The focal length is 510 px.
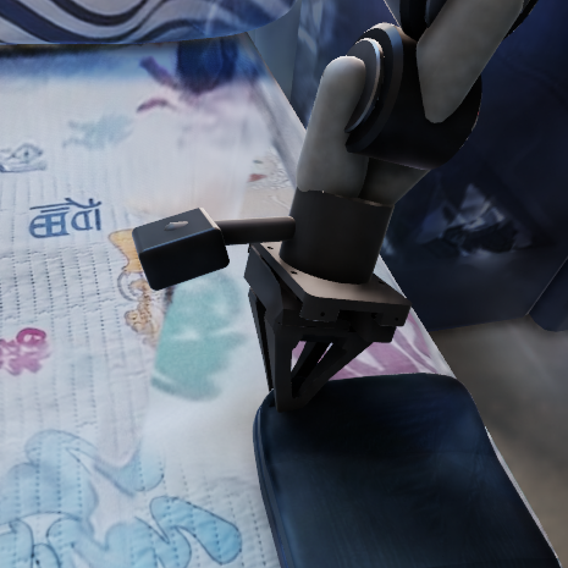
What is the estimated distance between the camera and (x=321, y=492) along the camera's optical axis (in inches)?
11.50

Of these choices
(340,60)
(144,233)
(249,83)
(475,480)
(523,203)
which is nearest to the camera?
(340,60)

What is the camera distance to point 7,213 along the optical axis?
47.0 cm

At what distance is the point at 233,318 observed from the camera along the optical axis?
1.384ft

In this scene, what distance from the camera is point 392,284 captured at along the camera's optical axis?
1.634 ft

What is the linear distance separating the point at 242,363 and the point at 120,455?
0.107 m

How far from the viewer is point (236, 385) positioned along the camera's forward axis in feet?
1.241

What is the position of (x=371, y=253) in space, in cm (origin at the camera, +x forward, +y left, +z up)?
(28.2, -4.9, 1.7)

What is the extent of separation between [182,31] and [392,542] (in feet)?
2.270

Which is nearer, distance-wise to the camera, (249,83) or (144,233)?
(144,233)

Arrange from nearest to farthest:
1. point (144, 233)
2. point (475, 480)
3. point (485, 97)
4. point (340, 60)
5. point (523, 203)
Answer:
point (340, 60)
point (144, 233)
point (475, 480)
point (485, 97)
point (523, 203)

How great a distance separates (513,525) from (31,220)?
45.0cm

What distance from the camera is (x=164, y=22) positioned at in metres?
0.699

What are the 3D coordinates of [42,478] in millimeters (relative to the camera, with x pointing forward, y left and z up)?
(319, 150, -120)

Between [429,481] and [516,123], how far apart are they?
1.630 feet

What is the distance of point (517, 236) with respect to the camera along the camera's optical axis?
0.810 meters

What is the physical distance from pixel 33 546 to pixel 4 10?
633mm

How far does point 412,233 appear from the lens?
0.743 metres

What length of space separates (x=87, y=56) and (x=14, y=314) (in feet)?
1.494

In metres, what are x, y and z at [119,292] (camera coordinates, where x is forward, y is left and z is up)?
(0.422, 0.135, -0.007)

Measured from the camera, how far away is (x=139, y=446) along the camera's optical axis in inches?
13.32

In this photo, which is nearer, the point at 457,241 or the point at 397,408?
the point at 397,408

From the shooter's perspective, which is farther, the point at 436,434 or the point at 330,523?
the point at 436,434
